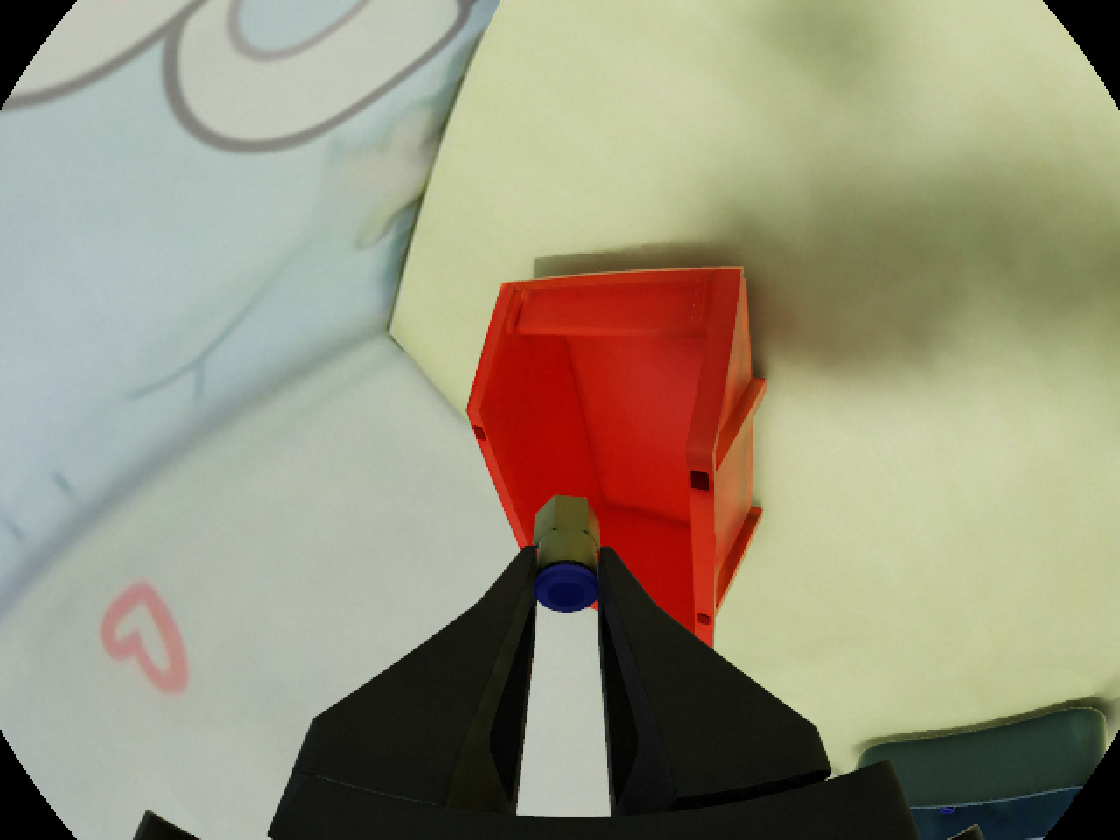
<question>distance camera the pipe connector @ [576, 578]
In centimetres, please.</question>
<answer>9.5 centimetres from the camera.</answer>
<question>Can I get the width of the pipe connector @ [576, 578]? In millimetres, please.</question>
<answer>Something like 14 millimetres.</answer>
